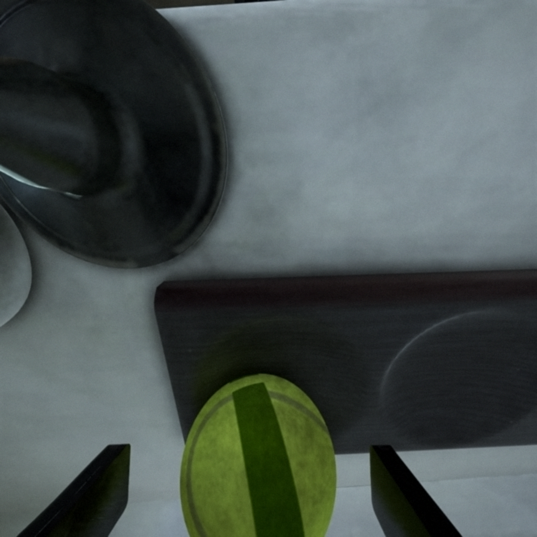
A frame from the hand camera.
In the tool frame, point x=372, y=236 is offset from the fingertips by 5.5 centimetres to the right, 8.8 centimetres up and 0.6 centimetres forward.
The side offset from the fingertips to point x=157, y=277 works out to 4.8 centimetres to the left.
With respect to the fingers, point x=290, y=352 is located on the right.
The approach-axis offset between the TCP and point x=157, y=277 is 1.0 centimetres.
